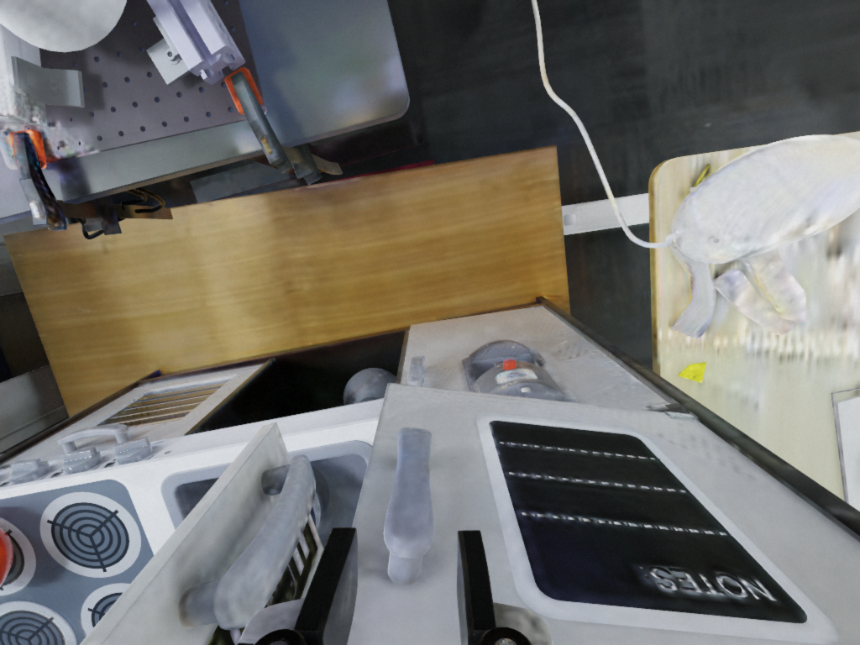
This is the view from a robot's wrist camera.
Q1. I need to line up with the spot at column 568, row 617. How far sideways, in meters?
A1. 0.062 m right

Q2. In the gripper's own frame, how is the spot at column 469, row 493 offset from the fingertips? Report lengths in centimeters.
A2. 3.0 cm right, 4.1 cm down, 10.9 cm forward

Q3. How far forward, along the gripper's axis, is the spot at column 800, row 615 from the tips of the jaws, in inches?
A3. approx. 1.9 in

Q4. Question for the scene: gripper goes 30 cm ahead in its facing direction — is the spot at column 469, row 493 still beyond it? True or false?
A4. false

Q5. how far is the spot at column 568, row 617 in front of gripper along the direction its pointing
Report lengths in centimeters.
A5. approx. 3.4 cm

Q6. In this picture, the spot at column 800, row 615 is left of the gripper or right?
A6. right

